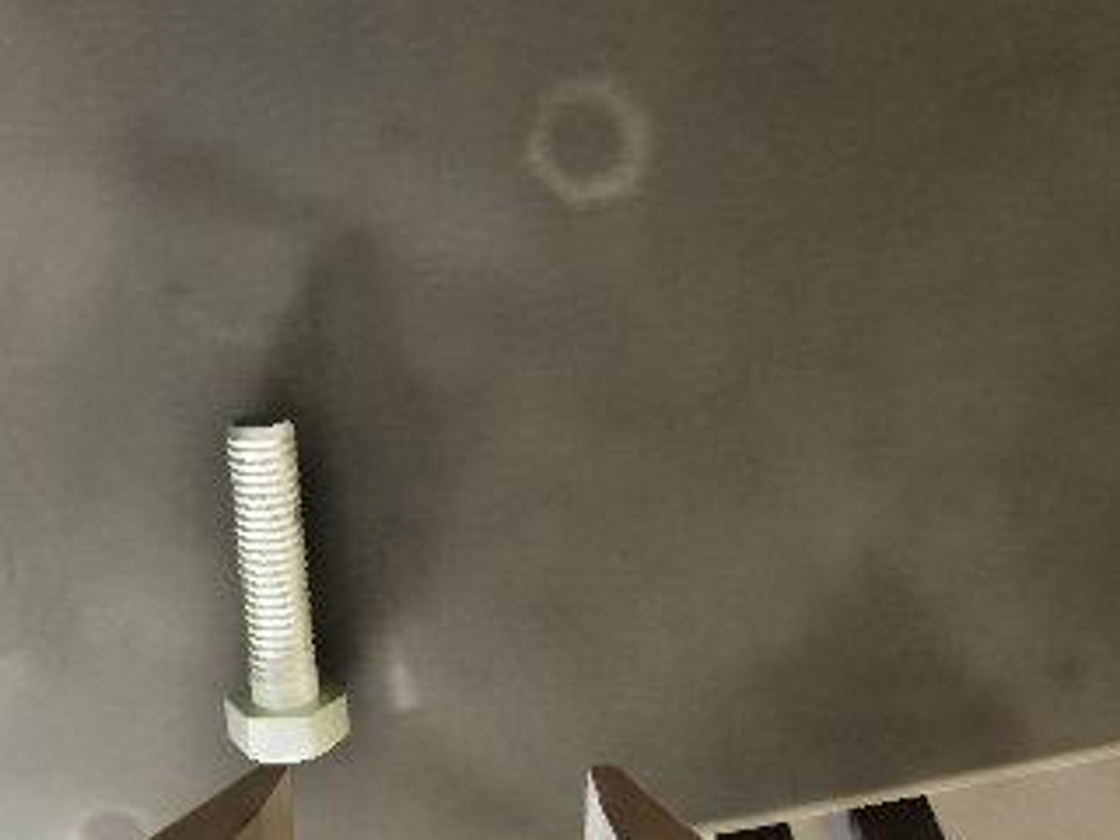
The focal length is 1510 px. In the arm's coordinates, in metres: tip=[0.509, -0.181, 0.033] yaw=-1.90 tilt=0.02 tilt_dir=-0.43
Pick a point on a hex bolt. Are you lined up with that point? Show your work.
Hex bolt: pixel (264, 498)
Spot straight below the gripper: (453, 575)
Gap right in the picture: about -0.022 m
Gap up in the picture: about 0.015 m
Picture right, in the arm's axes = (cos(yaw), sin(yaw)) = (cos(-1.90), sin(-1.90)) = (-0.323, -0.946)
Picture up, in the arm's axes = (-sin(yaw), cos(yaw)) = (0.946, -0.323)
Move = gap right * picture right + gap up * picture up = -0.022 * (-0.323, -0.946) + 0.015 * (0.946, -0.323) = (0.021, 0.016) m
Goal = tip + move = (0.509, -0.181) + (0.021, 0.016) = (0.530, -0.165) m
Distance to move = sqrt(0.021^2 + 0.016^2) = 0.026 m
Lined up (within 0.02 m)? 0.026 >= 0.02, so no
